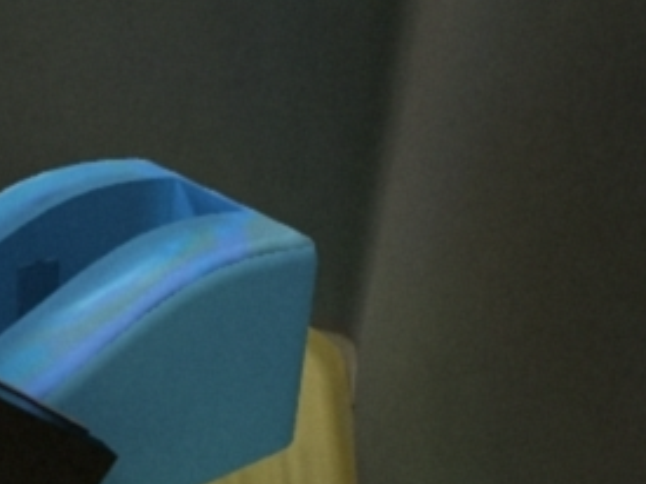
**Question:** If you measured from the camera, how much farther would the spot at pixel (268, 236) be than the spot at pixel (83, 445)?
**Answer:** roughly 0.032m

**Question:** From the camera's point of view, is the spot at pixel (55, 412) more than 0.05m away? Return a boolean.
**Answer:** true

**Question:** What's the camera depth reading for the spot at pixel (301, 238)?
**Answer:** roughly 0.150m

**Question:** depth from camera for the spot at pixel (203, 332)
**Answer:** roughly 0.135m

**Question:** Give the depth of the spot at pixel (3, 478) relative to the camera.
**Answer:** roughly 0.105m

